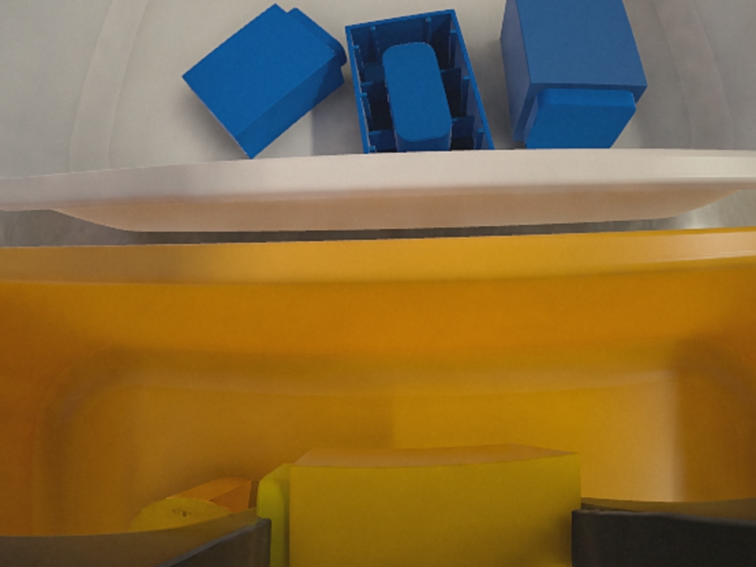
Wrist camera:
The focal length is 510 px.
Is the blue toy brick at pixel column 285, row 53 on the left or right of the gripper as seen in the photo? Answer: left
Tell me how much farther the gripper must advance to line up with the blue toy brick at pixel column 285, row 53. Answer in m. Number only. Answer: 0.069
